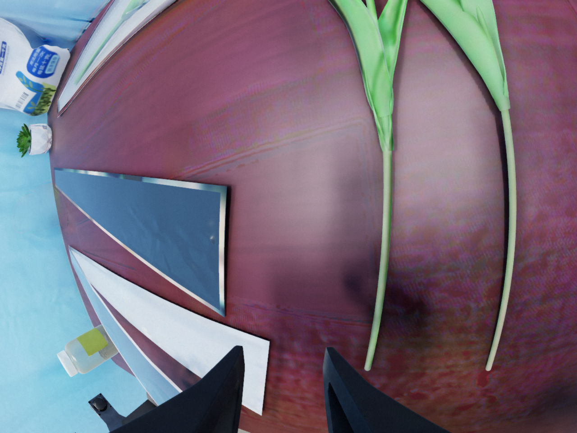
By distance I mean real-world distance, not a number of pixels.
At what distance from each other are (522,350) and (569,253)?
0.075 meters

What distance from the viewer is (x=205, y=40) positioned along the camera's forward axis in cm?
16.6

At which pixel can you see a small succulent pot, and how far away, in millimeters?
(37,145), 309 millimeters

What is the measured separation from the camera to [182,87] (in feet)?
0.602

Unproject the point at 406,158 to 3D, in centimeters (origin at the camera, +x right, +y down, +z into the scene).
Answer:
(6.5, -3.2, 13.2)

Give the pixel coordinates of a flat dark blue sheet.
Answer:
(181, 216)

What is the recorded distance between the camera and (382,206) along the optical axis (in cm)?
14.3

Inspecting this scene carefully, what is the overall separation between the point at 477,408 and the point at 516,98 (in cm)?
23.0

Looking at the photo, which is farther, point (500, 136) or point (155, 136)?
point (155, 136)

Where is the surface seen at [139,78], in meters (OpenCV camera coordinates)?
(-0.147, -0.135, 0.204)

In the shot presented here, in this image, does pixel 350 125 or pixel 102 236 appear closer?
pixel 350 125

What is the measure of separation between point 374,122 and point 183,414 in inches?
5.95

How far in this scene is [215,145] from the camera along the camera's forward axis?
0.595 ft

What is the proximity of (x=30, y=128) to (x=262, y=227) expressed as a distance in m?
0.492

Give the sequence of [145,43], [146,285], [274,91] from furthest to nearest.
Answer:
[146,285] → [145,43] → [274,91]

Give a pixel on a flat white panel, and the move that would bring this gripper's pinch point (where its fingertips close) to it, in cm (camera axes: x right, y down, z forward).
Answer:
[153,320], offset (-16.2, 6.8, 17.4)

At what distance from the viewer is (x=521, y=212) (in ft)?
0.355

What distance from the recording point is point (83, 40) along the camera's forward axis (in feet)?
0.816

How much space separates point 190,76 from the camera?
0.585ft

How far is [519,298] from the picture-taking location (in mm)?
115
